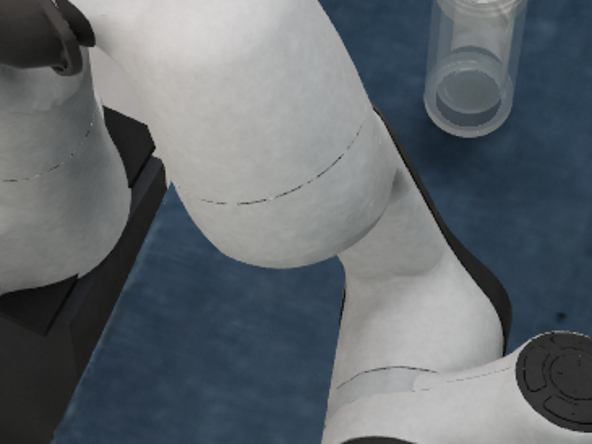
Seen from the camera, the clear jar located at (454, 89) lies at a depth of 2.3m.
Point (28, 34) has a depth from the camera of 1.6m.
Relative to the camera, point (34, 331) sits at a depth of 2.3m.
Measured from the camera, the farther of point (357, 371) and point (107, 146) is point (107, 146).
